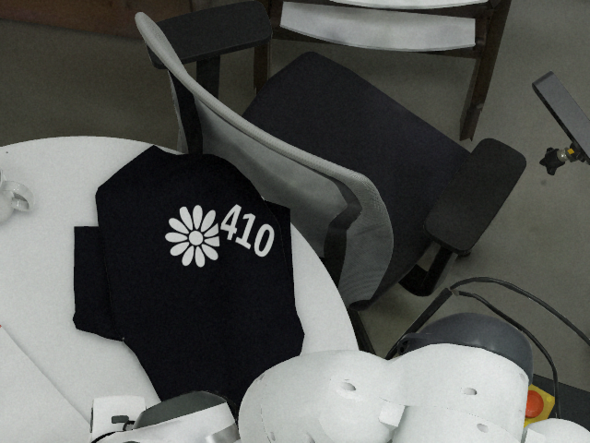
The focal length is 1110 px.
Q: Measure how far the office chair seen at (x=330, y=122) and the point at (x=330, y=344) are from each other. Measure in feet.
A: 2.0
Q: Measure how far the point at (x=325, y=32) and the point at (x=545, y=401) are from each other. Measure in feet.
A: 3.3
Q: Measure how far the point at (x=261, y=85) and the point at (x=575, y=28) are from each other. Measure in feet.
A: 2.9
Q: Measure how far the point at (x=334, y=75) and the point at (x=436, y=249) are from each other. Measure in feet.
A: 1.9
Q: From where this photo was taken, how far away is the point at (x=334, y=75) (feet)?
A: 7.3
Q: Compare the office chair seen at (x=330, y=122) with the point at (x=261, y=85): which one is closer to the camera?
A: office chair seen at (x=330, y=122)
